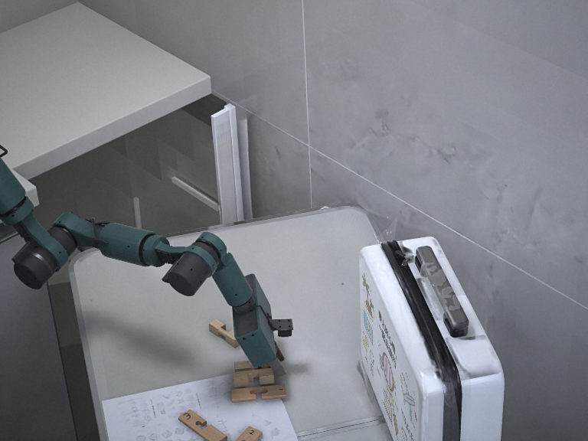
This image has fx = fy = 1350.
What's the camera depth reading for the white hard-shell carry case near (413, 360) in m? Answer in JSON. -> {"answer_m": 1.97}
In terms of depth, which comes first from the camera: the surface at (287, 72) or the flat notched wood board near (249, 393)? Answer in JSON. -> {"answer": "flat notched wood board near (249, 393)"}
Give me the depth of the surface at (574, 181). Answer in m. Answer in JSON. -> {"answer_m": 2.23}
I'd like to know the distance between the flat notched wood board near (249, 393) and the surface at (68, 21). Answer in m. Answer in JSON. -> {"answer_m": 1.27}
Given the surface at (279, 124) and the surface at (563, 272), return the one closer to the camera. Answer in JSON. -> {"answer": "surface at (563, 272)"}
